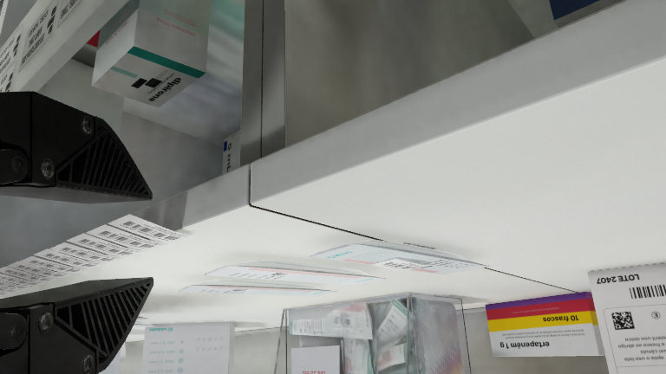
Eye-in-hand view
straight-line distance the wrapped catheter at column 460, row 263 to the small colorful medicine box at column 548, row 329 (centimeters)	37
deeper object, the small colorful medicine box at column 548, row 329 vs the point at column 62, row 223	point at column 62, row 223
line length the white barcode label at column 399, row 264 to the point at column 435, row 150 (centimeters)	14
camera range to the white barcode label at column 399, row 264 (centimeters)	27
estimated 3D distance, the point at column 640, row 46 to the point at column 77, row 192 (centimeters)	16
